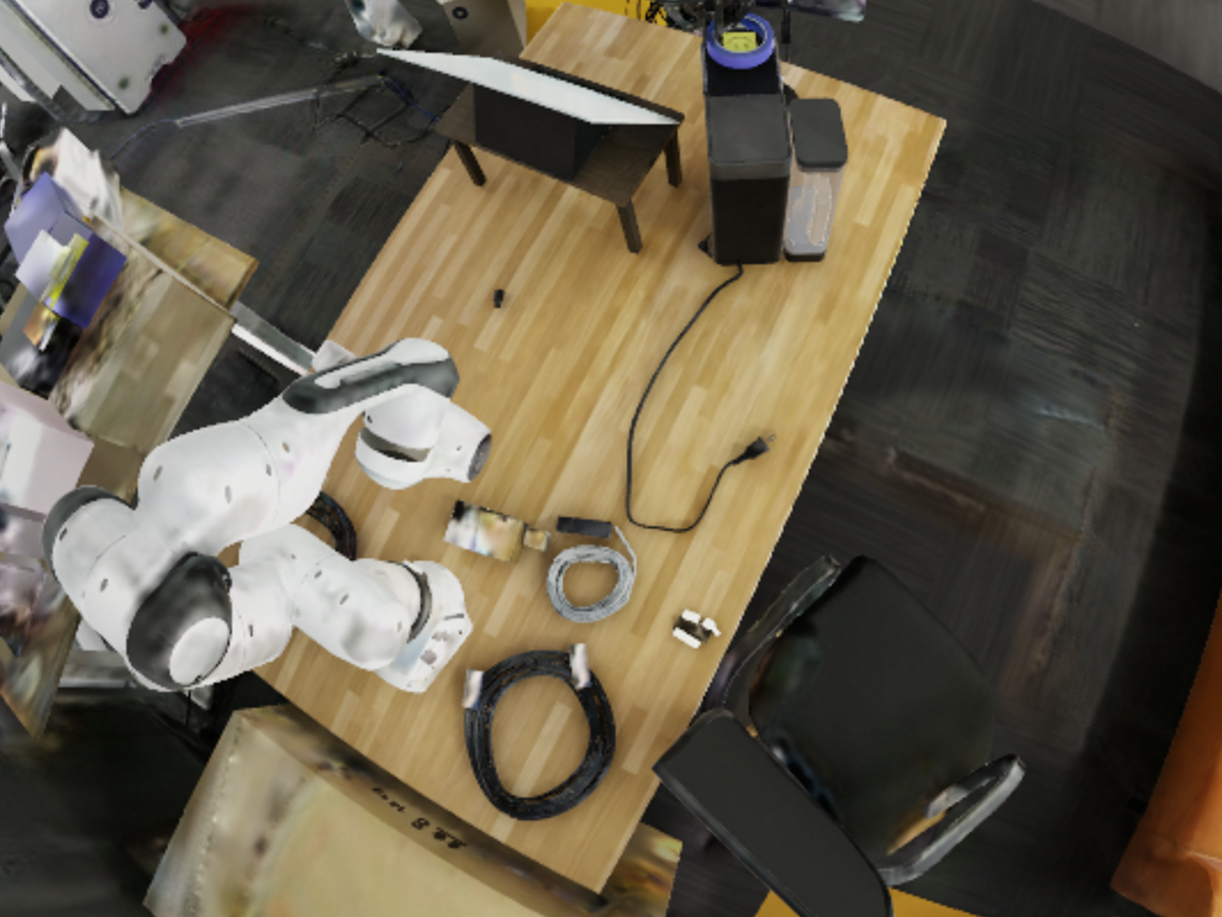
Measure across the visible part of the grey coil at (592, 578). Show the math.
Actual span ≈ 11.8 cm
Endpoints: (578, 547), (609, 615)
Apparent span = √((609 - 578)² + (615 - 547)²) = 75 px
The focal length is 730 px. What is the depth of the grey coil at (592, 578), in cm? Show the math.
Distance from the camera = focal length × actual span / apparent span = 730 × 11.8 / 75 = 114.9 cm
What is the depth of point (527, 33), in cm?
248.6
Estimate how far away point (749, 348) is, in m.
1.225
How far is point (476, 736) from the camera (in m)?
1.024
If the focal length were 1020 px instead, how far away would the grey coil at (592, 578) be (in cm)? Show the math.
Distance from the camera = focal length × actual span / apparent span = 1020 × 11.8 / 75 = 160.5 cm
